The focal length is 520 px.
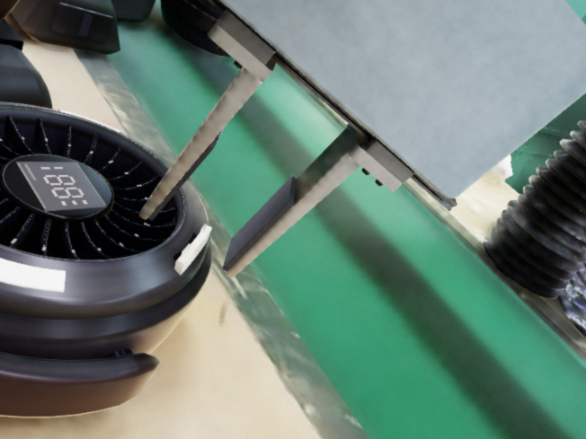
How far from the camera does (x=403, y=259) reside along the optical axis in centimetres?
65.3

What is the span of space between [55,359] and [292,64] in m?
0.162

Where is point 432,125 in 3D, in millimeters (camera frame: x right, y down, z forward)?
(56, -38, 208)

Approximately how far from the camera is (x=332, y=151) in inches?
9.60

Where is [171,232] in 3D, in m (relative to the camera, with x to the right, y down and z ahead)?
(-0.069, 0.008, 0.306)

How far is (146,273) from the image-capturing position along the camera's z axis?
0.857ft

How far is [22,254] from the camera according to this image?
232 mm

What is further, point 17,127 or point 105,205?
point 17,127

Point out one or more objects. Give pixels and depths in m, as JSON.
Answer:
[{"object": "white strip", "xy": [192, 254], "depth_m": 0.278}]

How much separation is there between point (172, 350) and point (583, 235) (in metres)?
0.581

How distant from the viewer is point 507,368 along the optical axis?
1.845ft

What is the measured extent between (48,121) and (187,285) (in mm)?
141

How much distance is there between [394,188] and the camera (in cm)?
22.8

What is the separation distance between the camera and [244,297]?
1.432ft

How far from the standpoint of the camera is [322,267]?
1.825 ft

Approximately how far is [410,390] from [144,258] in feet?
0.978

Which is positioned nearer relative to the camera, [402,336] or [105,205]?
[105,205]

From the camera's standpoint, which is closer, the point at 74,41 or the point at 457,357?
the point at 457,357
